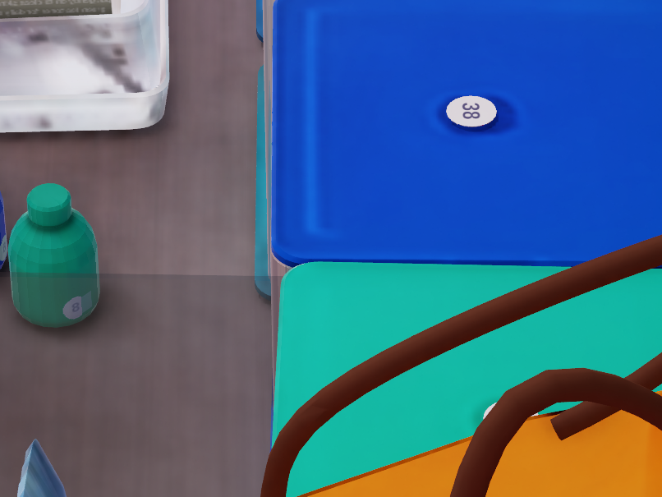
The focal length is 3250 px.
The 3D distance between the spot at pixel [6, 11] and the blue pouch at [45, 491] comes to 10.3 in.
From the lens, the spot at pixel [277, 241] is about 32.3 in away.
Of the pair the spot at pixel [613, 105] and the spot at pixel [6, 11], the one farther out is the spot at pixel [6, 11].
In the real scene, the spot at pixel [613, 105] and the spot at pixel [423, 118] are separated by 2.0 in, point to point.
The blue pouch at [45, 491] has a depth from the camera of 32.0 in.
A string stretched from the spot at pixel [277, 241] to the spot at pixel [420, 110] would measure 2.6 in.
From the viewpoint of this photo, the spot at pixel [423, 118] is 33.8 in away.
